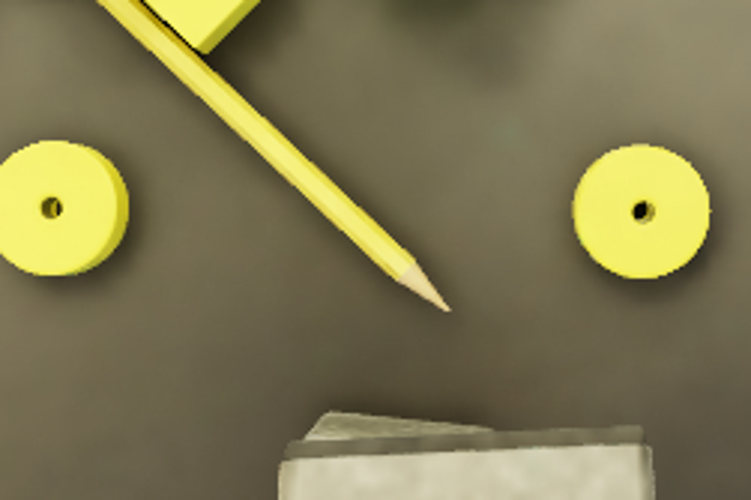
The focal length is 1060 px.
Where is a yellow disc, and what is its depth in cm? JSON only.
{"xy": [626, 241], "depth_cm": 28.6}
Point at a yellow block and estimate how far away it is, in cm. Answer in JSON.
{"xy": [207, 1], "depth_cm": 28.2}
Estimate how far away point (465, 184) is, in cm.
29.6
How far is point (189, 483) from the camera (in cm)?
29.3
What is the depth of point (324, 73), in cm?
29.7
